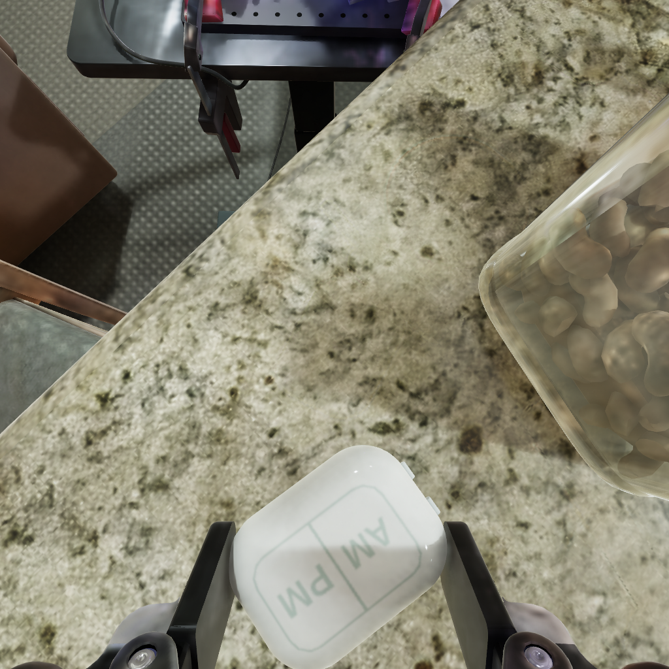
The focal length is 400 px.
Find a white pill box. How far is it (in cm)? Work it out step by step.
Pixel: (369, 566)
Edge pixels: (251, 620), (422, 493)
Size in the image = sqrt((422 - 251)^2 + (620 - 493)^2) = 213 px
Real size ≈ 5.7 cm
Depth = focal length * real size / size in the image = 400 * 5.7 / 213 = 10.7 cm
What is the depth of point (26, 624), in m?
0.166
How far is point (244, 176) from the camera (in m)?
1.257
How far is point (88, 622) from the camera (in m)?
0.166
